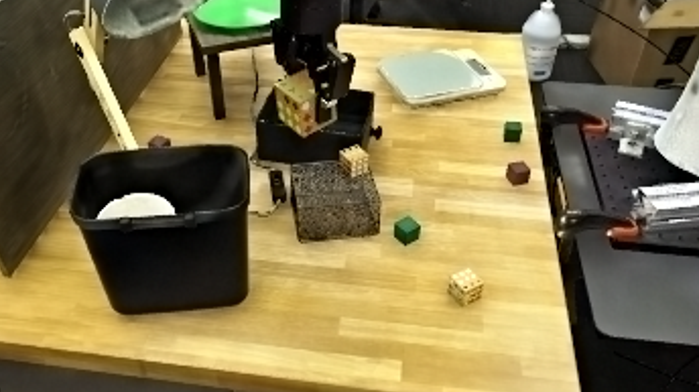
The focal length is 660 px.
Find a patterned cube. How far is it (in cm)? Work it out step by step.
Position in the image: (297, 86)
Edge pixels: (287, 77), (316, 129)
Size in pixels = sqrt((316 - 287)^2 + (129 - 77)^2) = 60 px
Real size ≈ 7.7 cm
Depth = focal length * real size / size in pixels = 660 * 7.7 / 60 = 84.7 cm
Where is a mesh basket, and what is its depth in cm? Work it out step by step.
Position in the image: (344, 198)
Edge pixels: (290, 204), (378, 194)
Size in pixels = sqrt((378 - 290)^2 + (204 - 194)^2) = 89 px
Real size ≈ 11.9 cm
Depth = focal length * real size / size in pixels = 660 * 11.9 / 89 = 88.2 cm
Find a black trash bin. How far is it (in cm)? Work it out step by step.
Position in the image: (181, 277)
Edge pixels: (157, 146), (166, 312)
Size in pixels = sqrt((166 - 157)^2 + (312 - 146)^2) = 166 px
Real size ≈ 19.7 cm
Depth = focal length * real size / size in pixels = 660 * 19.7 / 166 = 78.3 cm
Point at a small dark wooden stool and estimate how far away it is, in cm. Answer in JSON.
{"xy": [228, 37], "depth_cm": 105.2}
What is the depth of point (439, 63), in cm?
122.8
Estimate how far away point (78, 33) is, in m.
0.811
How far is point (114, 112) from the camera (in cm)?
83.3
